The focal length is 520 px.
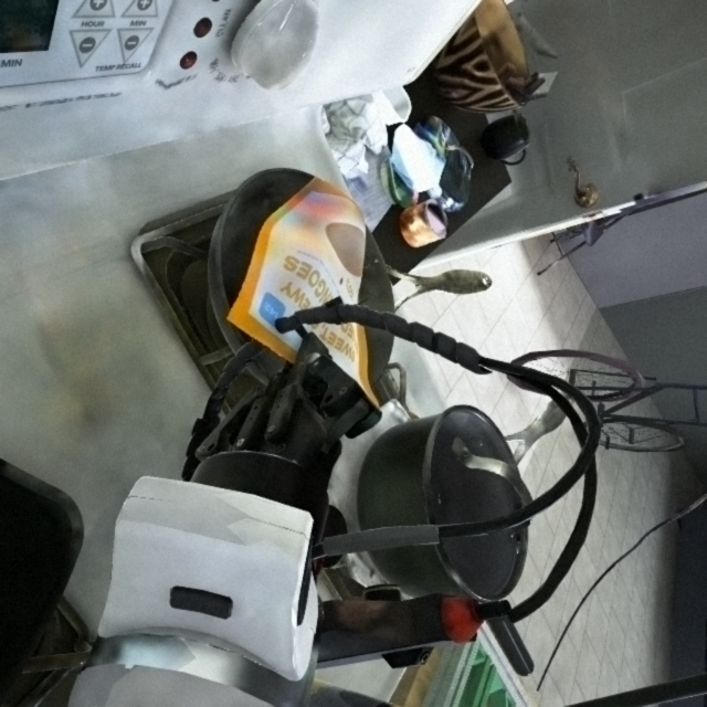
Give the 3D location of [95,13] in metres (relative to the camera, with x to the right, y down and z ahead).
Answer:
(-0.092, -0.122, 0.187)

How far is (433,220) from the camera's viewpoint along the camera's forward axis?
3.465 ft

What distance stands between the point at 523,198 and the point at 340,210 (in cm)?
137.6

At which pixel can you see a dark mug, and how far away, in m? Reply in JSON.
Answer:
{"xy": [513, 126], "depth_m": 1.320}

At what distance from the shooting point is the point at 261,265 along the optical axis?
0.352 metres

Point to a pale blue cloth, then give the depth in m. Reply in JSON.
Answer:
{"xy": [411, 155], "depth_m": 1.053}

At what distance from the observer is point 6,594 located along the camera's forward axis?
0.272 metres

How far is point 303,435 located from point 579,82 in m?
1.658

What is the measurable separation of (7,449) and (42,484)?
0.053 meters

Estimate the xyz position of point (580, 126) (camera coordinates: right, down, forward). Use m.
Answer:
(0.663, -0.663, 1.525)

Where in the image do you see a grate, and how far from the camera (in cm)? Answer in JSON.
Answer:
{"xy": [83, 633], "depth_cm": 33.2}

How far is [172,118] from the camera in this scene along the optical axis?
0.274 m

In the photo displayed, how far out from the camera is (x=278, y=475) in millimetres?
245

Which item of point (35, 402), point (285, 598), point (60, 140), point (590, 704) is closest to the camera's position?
point (285, 598)

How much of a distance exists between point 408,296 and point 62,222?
311mm

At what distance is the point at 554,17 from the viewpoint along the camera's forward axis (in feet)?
5.175

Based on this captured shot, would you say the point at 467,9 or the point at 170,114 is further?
the point at 467,9

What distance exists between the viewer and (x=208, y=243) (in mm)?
485

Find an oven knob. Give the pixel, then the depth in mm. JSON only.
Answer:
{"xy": [264, 44], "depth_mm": 251}

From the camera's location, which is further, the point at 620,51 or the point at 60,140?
the point at 620,51

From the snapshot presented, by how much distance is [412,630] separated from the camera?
0.242m
